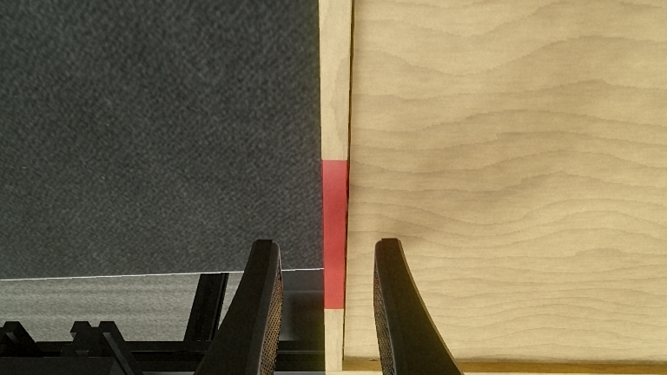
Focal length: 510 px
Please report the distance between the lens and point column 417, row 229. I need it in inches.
It's 5.6 inches away.
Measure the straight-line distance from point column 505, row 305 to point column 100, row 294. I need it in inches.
Around 64.2 inches.
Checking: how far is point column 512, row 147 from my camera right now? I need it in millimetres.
Depth: 122 millimetres.
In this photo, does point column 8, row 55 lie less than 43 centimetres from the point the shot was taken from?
yes
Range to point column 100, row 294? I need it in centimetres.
156.9 centimetres from the camera.
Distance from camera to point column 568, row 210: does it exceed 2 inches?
yes
